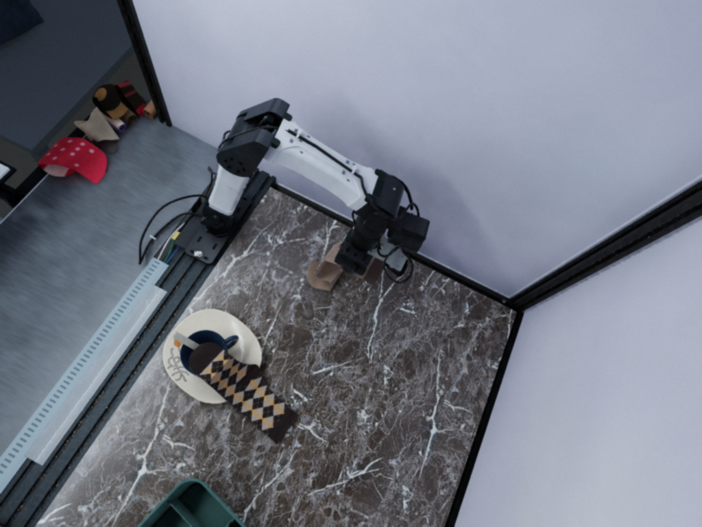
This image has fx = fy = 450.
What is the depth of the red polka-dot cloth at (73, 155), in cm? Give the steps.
Physical size ≈ 9.0 cm
Endpoints: (70, 174), (77, 137)
Size in pixels = √((77 - 70)² + (174 - 137)²) = 38 px
Depth = focal length × physical size / size in pixels = 450 × 9.0 / 38 = 106.6 cm
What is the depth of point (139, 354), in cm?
94.6
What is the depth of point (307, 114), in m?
0.897
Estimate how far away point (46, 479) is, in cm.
83.8
